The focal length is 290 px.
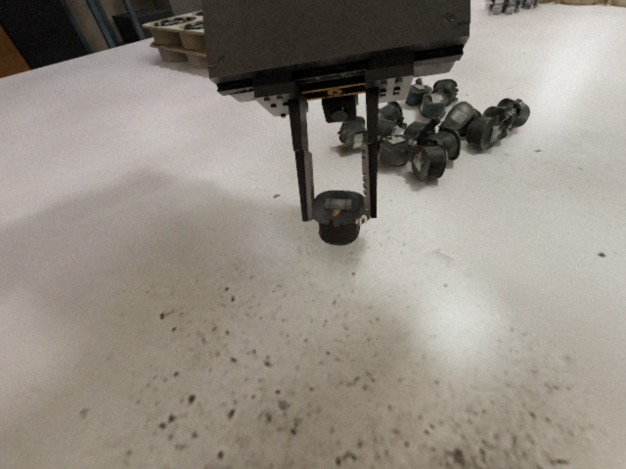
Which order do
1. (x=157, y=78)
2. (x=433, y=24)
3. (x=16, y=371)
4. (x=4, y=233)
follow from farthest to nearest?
(x=157, y=78)
(x=4, y=233)
(x=16, y=371)
(x=433, y=24)

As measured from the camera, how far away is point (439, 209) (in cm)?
26.0

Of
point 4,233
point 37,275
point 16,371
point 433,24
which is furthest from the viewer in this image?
point 4,233

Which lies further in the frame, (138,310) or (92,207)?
(92,207)

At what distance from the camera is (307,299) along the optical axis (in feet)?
0.674

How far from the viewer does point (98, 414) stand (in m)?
0.163

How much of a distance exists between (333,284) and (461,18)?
0.171m

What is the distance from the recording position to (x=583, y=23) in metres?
0.654

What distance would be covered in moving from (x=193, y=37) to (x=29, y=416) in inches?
25.68

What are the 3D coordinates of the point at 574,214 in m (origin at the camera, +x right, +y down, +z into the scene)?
(0.220, -0.017, 0.244)

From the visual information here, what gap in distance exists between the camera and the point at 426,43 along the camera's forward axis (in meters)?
0.150

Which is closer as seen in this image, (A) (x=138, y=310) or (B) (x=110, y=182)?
(A) (x=138, y=310)

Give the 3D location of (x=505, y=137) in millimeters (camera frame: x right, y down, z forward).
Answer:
(224, -114, 339)

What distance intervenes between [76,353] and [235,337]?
10.4 cm

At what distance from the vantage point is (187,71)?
617 mm

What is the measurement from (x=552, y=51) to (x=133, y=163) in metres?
0.735

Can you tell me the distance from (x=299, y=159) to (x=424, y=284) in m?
0.123

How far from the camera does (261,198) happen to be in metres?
0.290

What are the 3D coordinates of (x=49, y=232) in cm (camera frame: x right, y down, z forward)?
(-25.3, -0.2, 27.8)

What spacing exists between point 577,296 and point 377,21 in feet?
0.696

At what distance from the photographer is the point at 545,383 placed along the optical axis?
0.158 metres

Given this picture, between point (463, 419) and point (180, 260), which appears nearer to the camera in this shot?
point (463, 419)

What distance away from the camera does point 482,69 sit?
0.498 metres
